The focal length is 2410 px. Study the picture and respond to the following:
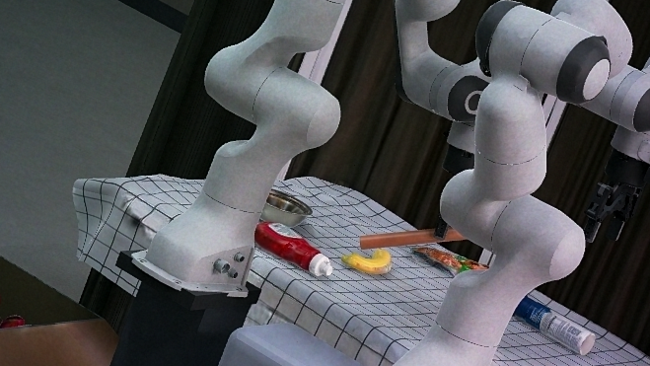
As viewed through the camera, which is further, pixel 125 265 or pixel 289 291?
pixel 289 291

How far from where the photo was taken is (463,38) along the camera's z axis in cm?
500.7

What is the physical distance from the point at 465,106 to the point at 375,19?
832 mm

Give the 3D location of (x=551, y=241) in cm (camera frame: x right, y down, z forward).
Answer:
(35.4, 9.1, 376.2)

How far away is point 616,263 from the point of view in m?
4.877

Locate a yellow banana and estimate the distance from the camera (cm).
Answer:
(367, 266), 459.2 cm

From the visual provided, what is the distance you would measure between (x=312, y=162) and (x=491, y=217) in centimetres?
139.2

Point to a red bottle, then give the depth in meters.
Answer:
[285, 241], 4.466 meters

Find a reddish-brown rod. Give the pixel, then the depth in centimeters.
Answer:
(389, 237), 444.8 centimeters

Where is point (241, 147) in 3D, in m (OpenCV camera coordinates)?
(-0.141, -0.060, 4.063)

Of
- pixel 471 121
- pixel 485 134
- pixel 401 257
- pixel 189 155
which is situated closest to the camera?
pixel 485 134

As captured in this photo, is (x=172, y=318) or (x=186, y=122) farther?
(x=186, y=122)

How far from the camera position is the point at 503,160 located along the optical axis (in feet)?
12.033

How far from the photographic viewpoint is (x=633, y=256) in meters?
4.858

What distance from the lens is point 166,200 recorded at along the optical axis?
180.14 inches

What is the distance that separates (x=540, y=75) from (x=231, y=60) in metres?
0.663

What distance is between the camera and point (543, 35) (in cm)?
361.1

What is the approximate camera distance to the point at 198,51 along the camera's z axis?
558.0 centimetres

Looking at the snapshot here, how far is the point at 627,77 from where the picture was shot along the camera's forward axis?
156.48 inches

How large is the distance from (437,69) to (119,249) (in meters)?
0.712
